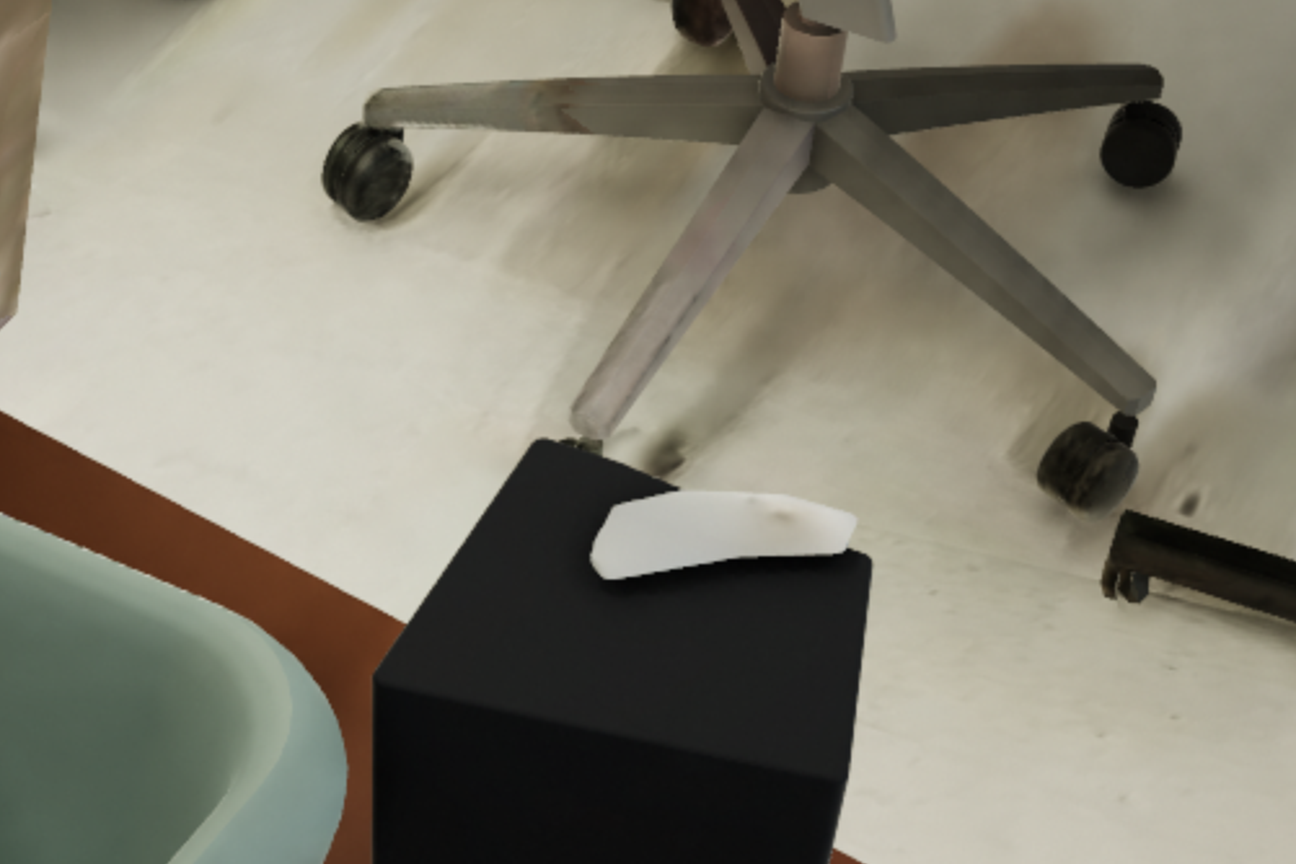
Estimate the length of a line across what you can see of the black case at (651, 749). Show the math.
Real size ≈ 12.9 cm
Edge pixels: (372, 686), (845, 794)
Apparent size = √((845 - 372)² + (794 - 686)²) = 485 px
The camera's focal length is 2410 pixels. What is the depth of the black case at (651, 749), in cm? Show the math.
Distance from the camera = focal length × real size / apparent size = 2410 × 12.9 / 485 = 64.1 cm
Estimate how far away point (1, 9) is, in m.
0.801
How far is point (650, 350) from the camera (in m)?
1.699
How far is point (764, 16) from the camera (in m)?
1.939
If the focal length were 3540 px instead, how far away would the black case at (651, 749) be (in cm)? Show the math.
Distance from the camera = focal length × real size / apparent size = 3540 × 12.9 / 485 = 94.2 cm
